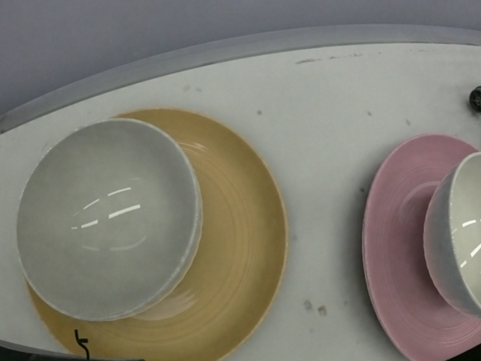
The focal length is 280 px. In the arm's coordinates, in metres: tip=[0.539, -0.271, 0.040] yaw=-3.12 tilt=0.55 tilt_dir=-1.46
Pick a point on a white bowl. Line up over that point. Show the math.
White bowl: pixel (125, 250)
Where the gripper would land: (214, 325)
Error right in the picture ≈ -0.063 m
Error up in the picture ≈ 0.048 m
Picture right, in the arm's axes = (cos(yaw), sin(yaw)) = (cos(-3.12), sin(-3.12)) = (-1.000, -0.022)
Picture up, in the arm's axes = (-sin(yaw), cos(yaw)) = (0.022, -1.000)
Move = error right · picture right + error up · picture up = -0.063 · (-1.000, -0.022) + 0.048 · (0.022, -1.000) = (0.064, -0.047) m
New position = tip + move = (0.539, -0.271) + (0.064, -0.047) = (0.603, -0.318) m
Distance to move = √(0.064² + (-0.047)²) = 0.079 m
Already lined up (within 0.02 m)? 0.079 ≥ 0.02, so no
